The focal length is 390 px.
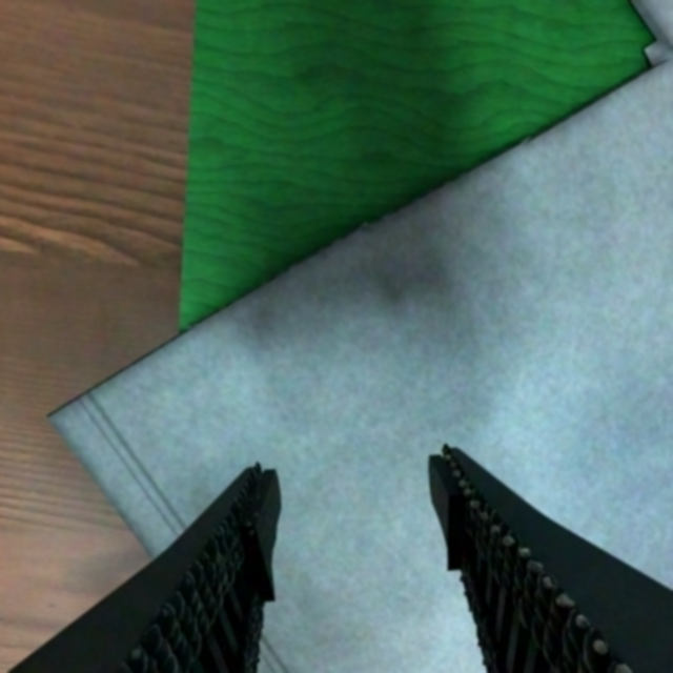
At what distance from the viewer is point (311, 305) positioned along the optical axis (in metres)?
0.146

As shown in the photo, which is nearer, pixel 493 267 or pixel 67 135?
pixel 493 267

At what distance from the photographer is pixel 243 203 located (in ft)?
0.475

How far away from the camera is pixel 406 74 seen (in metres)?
0.144

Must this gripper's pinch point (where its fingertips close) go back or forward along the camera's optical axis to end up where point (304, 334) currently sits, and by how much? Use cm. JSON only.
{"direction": "forward", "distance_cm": 4.8}

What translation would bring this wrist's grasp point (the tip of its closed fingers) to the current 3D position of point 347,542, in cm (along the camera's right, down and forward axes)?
(0.0, 4.7, 5.8)

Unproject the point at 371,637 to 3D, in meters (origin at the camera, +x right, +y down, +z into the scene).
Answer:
(0.015, 0.126, 0.162)

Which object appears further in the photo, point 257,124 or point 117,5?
point 117,5

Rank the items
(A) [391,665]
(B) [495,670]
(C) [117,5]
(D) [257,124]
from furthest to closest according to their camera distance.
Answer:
(C) [117,5], (A) [391,665], (D) [257,124], (B) [495,670]

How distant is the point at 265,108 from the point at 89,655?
0.154 meters

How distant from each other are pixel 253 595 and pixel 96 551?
25.5cm

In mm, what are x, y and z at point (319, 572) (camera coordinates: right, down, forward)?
(-7, 96, 157)

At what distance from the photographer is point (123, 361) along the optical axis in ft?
0.832

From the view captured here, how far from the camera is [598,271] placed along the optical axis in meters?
0.151

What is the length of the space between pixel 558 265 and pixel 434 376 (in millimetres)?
64

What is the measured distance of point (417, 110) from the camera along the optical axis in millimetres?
145

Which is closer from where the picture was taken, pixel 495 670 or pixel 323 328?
pixel 495 670

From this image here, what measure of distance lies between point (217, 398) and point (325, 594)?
0.092m

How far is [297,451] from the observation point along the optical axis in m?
0.151

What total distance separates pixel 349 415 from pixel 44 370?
0.716 feet

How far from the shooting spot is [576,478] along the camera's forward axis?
160 mm

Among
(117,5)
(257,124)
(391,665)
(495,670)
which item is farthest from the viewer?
(117,5)

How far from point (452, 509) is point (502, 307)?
0.313 ft

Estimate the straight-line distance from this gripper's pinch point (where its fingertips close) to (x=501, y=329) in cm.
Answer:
8.8

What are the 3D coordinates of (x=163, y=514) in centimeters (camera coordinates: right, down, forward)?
(-6.7, 6.9, 15.1)

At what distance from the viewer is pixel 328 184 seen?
0.146 metres

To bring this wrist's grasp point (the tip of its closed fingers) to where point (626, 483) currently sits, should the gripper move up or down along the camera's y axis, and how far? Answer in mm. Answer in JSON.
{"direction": "down", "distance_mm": 26}
